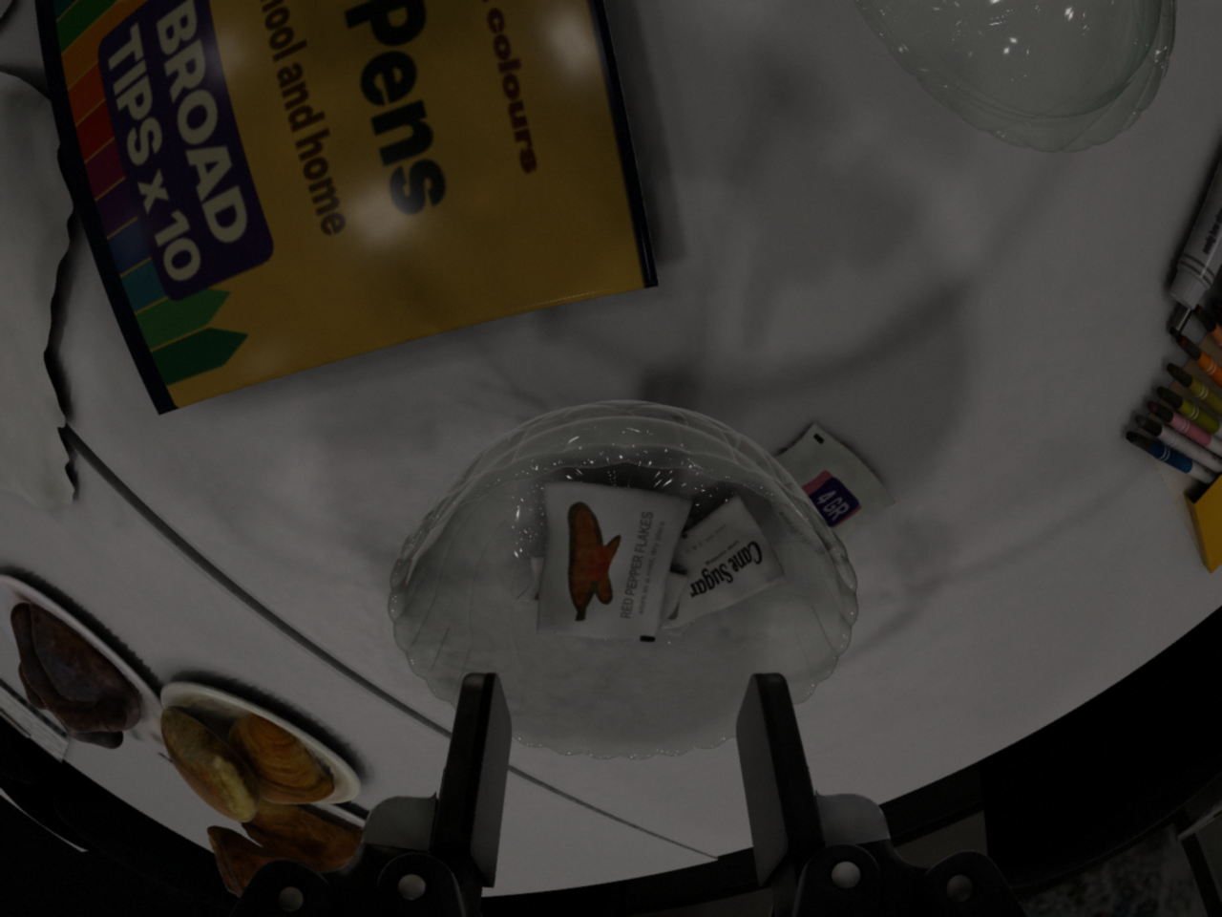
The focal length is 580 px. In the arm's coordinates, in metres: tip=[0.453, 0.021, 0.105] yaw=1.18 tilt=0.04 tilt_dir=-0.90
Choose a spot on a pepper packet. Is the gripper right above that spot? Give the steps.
Pepper packet: at (595, 597)
Where the gripper would land: (624, 470)
Gap right in the picture ≈ -0.009 m
Gap up in the picture ≈ -0.039 m
Picture right, in the arm's axes = (cos(yaw), sin(yaw)) = (cos(1.18), sin(1.18)) = (0.381, 0.925)
Picture up, in the arm's axes = (-sin(yaw), cos(yaw)) = (-0.925, 0.381)
Move = gap right * picture right + gap up * picture up = -0.009 * (0.381, 0.925) + (-0.039) * (-0.925, 0.381) = (0.033, -0.023) m
Target = tip + move = (0.453, 0.021) + (0.033, -0.023) = (0.486, -0.002) m
Length of the move = sqrt(0.033^2 + (-0.023)^2) = 0.040 m
Lined up (within 0.02 m)? 0.040 >= 0.02, so no
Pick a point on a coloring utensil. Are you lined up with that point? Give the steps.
Coloring utensil: at (1193, 452)
Where the gripper would land: (624, 470)
Gap right in the picture ≈ 0.248 m
Gap up in the picture ≈ 0.013 m
Picture right, in the arm's axes = (cos(yaw), sin(yaw)) = (cos(1.18), sin(1.18)) = (0.381, 0.925)
Picture up, in the arm's axes = (-sin(yaw), cos(yaw)) = (-0.925, 0.381)
Move = gap right * picture right + gap up * picture up = 0.248 * (0.381, 0.925) + 0.013 * (-0.925, 0.381) = (0.082, 0.234) m
Target = tip + move = (0.453, 0.021) + (0.082, 0.234) = (0.535, 0.255) m
Length of the move = sqrt(0.082^2 + 0.234^2) = 0.248 m
Lined up (within 0.02 m)? 0.248 >= 0.02, so no
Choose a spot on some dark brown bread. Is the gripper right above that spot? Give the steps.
Dark brown bread: at (107, 695)
Where the gripper would land: (624, 470)
Gap right in the picture ≈ -0.342 m
Gap up in the picture ≈ -0.181 m
Picture right, in the arm's axes = (cos(yaw), sin(yaw)) = (cos(1.18), sin(1.18)) = (0.381, 0.925)
Picture up, in the arm's axes = (-sin(yaw), cos(yaw)) = (-0.925, 0.381)
Move = gap right * picture right + gap up * picture up = -0.342 * (0.381, 0.925) + (-0.181) * (-0.925, 0.381) = (0.037, -0.385) m
Target = tip + move = (0.453, 0.021) + (0.037, -0.385) = (0.490, -0.364) m
Length of the move = sqrt(0.037^2 + (-0.385)^2) = 0.387 m
Lined up (within 0.02 m)? 0.387 >= 0.02, so no
